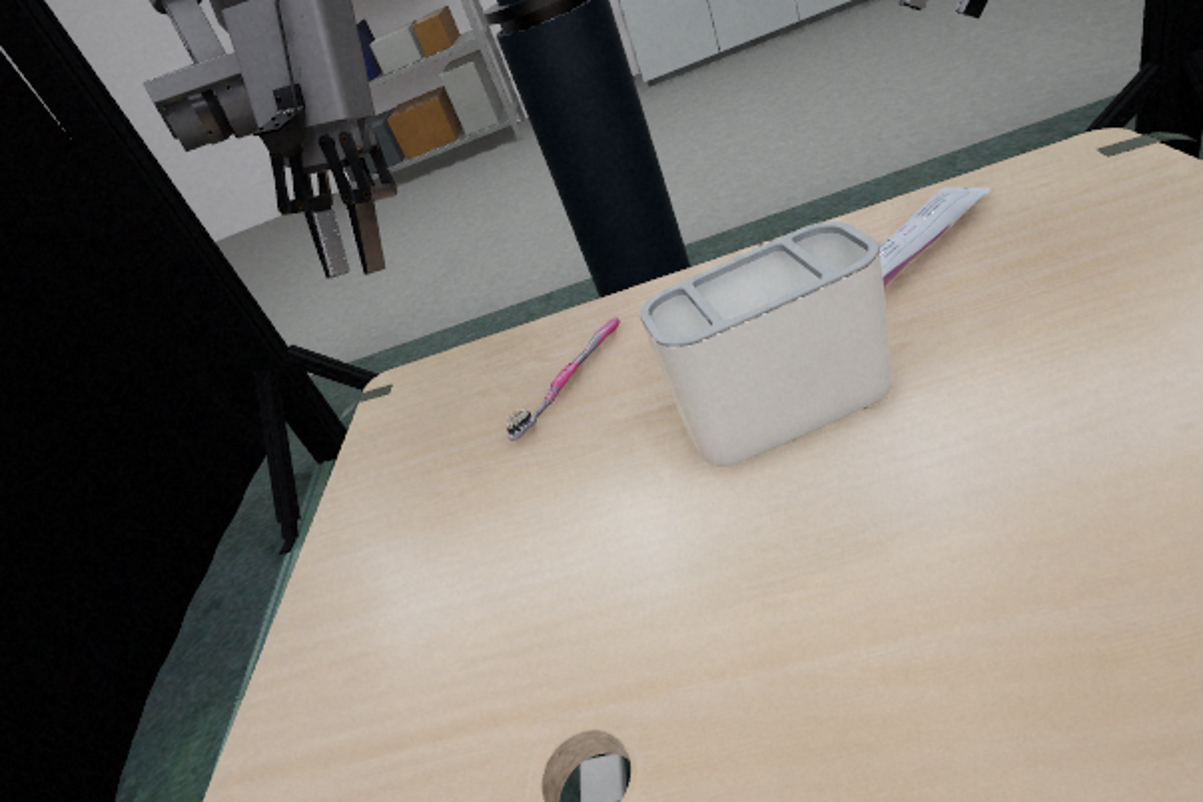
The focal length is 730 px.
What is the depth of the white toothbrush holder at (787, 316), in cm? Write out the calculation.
Real size ≈ 14.9 cm
Edges: (668, 387), (885, 297)
Size in the image = sqrt((885 - 668)^2 + (387 - 297)^2) = 235 px
Depth = focal length * real size / size in the image = 730 * 14.9 / 235 = 46.3 cm
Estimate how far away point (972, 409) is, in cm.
47.7
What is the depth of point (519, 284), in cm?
241.7
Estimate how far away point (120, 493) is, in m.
1.622
